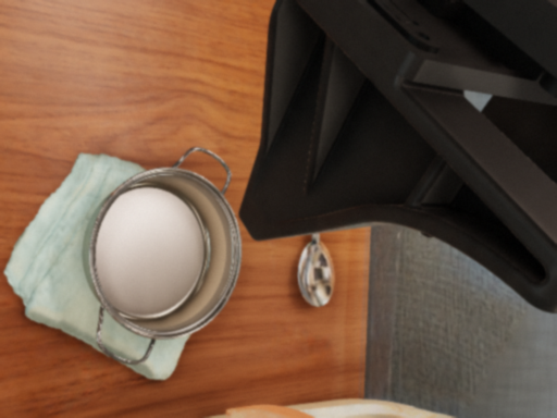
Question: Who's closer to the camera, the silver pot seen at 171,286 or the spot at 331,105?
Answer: The spot at 331,105

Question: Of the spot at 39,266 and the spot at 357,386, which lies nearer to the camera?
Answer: The spot at 39,266

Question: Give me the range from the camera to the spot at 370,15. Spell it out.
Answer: One hundred forty-nine millimetres

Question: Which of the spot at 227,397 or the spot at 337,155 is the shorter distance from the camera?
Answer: The spot at 337,155

